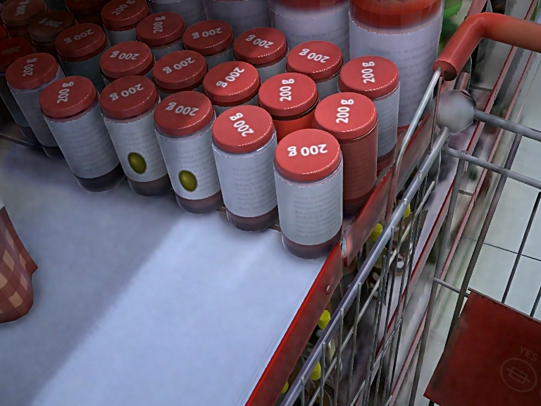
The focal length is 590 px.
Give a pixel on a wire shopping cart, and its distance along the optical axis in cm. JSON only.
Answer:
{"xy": [482, 345], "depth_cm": 61.1}

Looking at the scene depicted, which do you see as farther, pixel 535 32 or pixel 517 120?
pixel 517 120

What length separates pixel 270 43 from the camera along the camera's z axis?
571 millimetres

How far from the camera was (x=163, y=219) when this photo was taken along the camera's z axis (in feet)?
1.895

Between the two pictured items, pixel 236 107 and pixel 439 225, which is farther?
pixel 439 225

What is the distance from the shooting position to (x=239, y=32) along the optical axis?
2.041 ft

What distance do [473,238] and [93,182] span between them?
3.860 ft

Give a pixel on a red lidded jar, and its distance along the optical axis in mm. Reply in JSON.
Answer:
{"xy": [313, 208], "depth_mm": 470}

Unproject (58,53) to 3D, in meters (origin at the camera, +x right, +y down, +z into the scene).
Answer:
(-0.223, -0.157, 0.617)

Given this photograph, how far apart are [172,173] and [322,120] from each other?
0.150 m

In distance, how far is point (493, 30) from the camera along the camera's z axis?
21.87 inches

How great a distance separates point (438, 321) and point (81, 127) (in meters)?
1.075

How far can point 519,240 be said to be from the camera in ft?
4.947

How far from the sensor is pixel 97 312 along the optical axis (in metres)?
0.515

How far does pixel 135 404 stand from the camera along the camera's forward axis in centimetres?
45.3

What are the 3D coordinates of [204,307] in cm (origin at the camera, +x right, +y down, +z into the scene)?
(-5.6, 9.0, 50.3)

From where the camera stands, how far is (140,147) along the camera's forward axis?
54.9 centimetres

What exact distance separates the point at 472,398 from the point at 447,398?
0.030m
